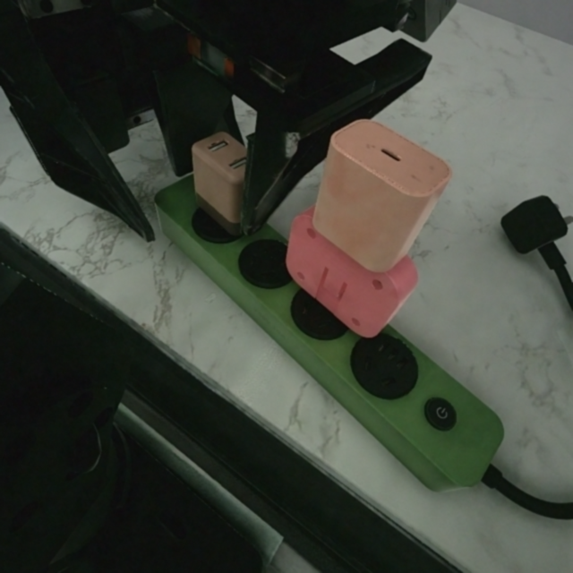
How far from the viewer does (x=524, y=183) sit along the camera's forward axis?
1.123ft

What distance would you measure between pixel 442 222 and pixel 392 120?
0.142 meters

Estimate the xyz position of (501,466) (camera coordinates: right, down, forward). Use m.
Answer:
(0.120, 0.101, 0.201)

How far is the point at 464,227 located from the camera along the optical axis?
0.301 meters

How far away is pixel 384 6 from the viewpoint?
0.150 m

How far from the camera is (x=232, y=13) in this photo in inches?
5.07

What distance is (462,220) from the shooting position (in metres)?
0.305

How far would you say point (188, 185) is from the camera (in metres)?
0.250

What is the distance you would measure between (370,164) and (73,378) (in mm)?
107

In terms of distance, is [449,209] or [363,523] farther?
[449,209]

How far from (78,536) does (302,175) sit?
18.7 centimetres

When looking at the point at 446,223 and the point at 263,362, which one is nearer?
the point at 263,362

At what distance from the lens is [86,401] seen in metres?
0.083

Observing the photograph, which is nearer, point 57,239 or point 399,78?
point 399,78

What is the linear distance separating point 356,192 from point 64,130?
158 millimetres

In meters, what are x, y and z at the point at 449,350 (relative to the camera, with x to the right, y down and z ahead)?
(0.108, 0.042, 0.237)

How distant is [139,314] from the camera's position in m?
0.226
